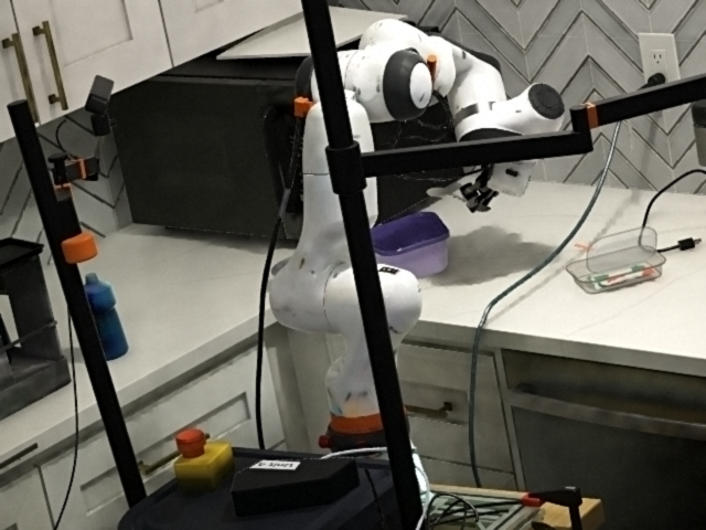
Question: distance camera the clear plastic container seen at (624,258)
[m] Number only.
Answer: 4.11

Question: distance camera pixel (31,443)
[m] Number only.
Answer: 4.00

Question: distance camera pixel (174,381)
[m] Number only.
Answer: 4.28

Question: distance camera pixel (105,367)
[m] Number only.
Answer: 3.78

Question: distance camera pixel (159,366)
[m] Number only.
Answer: 4.20

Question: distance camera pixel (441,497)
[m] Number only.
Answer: 3.89

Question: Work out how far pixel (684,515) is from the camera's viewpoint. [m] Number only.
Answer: 3.97

